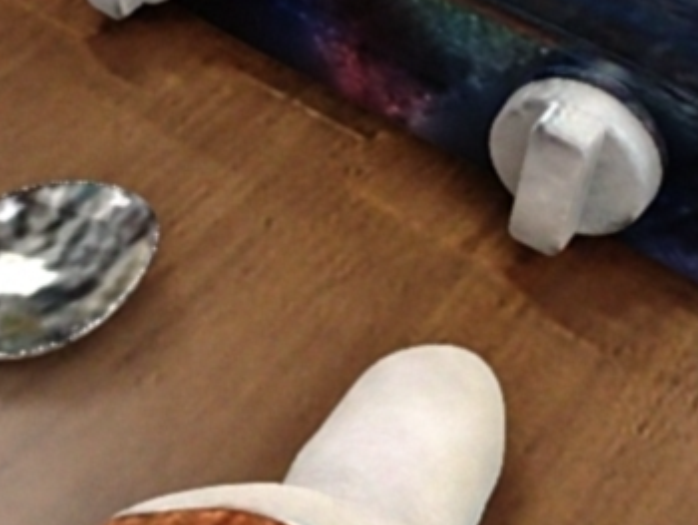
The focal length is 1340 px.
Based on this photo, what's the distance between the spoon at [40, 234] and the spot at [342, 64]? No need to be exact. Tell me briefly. I get 0.06 meters.
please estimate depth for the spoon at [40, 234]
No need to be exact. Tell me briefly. The spoon at [40, 234] sits about 0.22 meters away.
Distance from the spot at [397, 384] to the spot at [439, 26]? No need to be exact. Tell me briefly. 0.06 meters or so.
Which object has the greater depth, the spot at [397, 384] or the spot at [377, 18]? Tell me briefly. The spot at [377, 18] is the more distant one.
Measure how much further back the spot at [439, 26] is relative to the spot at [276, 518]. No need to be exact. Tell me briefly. The spot at [439, 26] is farther by 0.07 meters.
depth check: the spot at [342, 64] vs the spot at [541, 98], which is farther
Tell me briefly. The spot at [342, 64].
